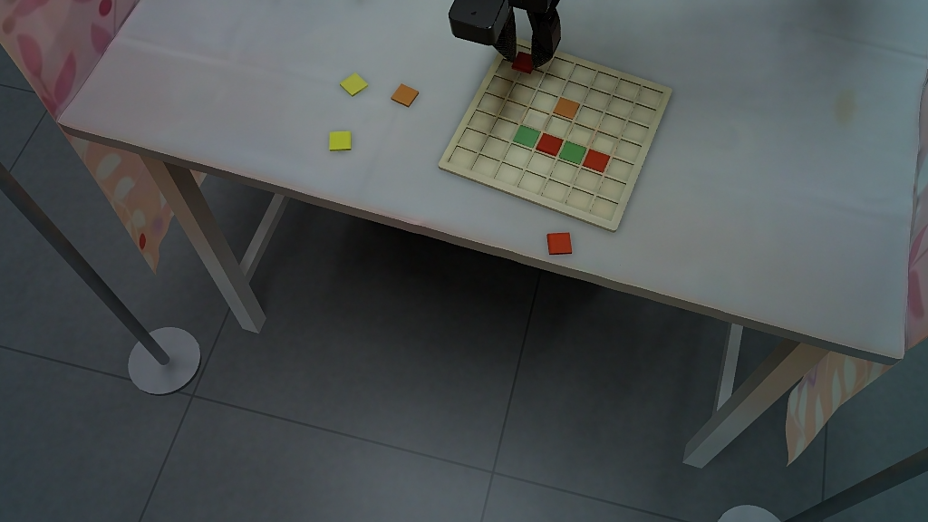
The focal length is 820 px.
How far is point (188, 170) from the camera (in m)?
1.195
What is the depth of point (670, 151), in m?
0.975
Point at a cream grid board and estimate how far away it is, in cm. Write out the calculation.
Location: (633, 102)
Endpoints: (473, 98), (644, 161)
Size in pixels = sqrt((644 - 473)**2 + (161 - 98)**2) = 182 px
True size ~ 21.8 cm
Depth = focal length * true size / size in pixels = 820 * 21.8 / 182 = 98.2 cm
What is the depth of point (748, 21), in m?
1.071
